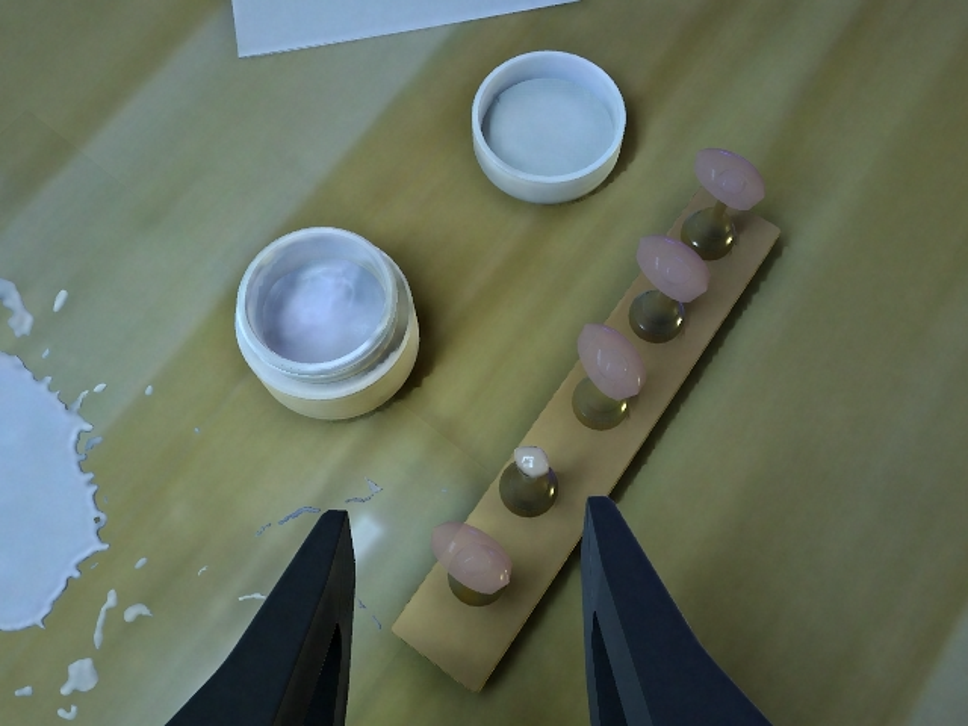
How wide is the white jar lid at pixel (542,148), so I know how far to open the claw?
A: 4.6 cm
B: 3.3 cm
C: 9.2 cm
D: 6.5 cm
B
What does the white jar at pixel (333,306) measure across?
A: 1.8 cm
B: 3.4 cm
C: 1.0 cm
B
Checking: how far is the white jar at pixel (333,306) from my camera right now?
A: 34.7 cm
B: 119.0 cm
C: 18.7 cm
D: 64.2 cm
C
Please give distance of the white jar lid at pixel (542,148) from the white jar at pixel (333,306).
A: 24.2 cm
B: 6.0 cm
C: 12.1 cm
B
